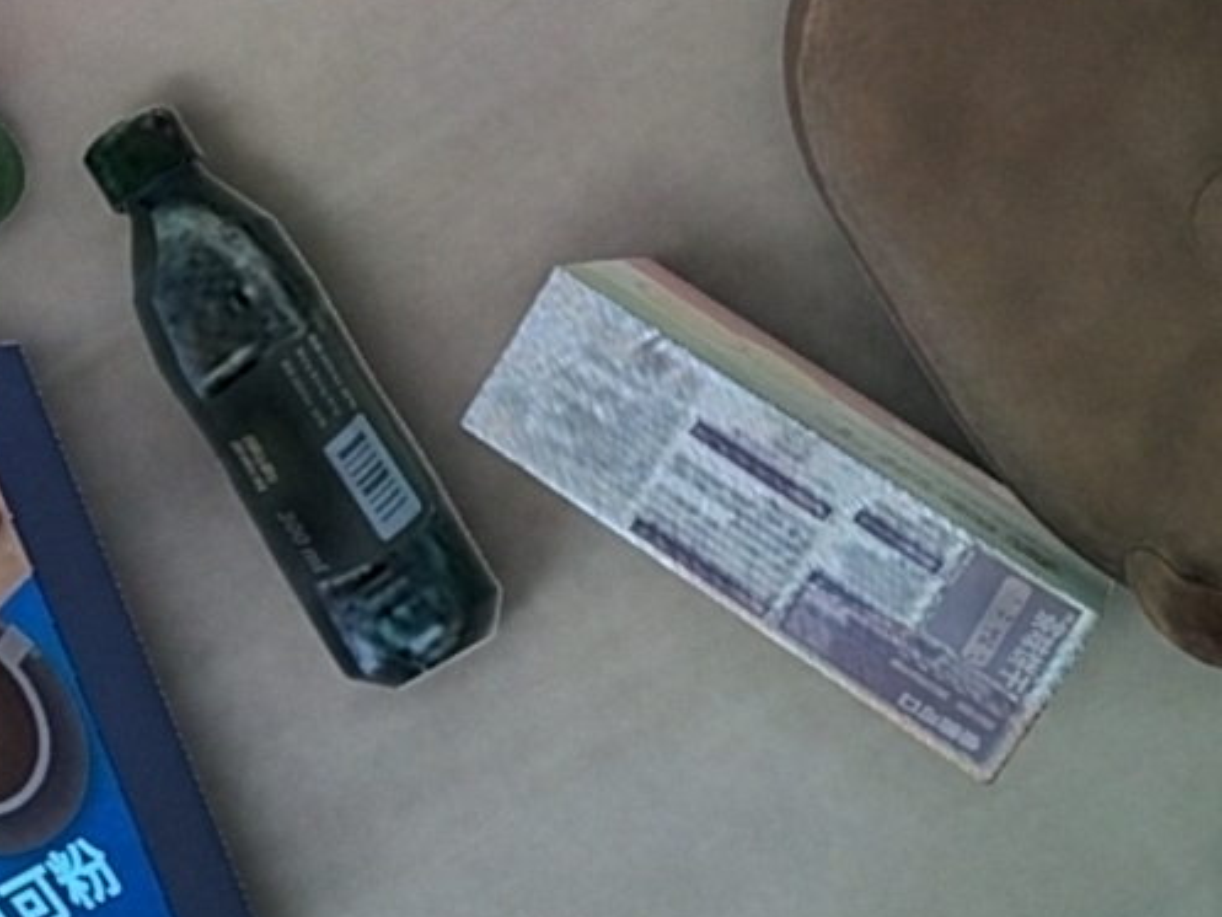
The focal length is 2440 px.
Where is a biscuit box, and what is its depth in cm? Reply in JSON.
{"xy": [716, 507], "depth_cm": 58.7}
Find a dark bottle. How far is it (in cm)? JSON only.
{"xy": [259, 357], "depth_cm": 67.3}
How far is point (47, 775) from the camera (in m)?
0.704
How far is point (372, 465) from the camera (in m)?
0.667
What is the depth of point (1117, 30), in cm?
57.2
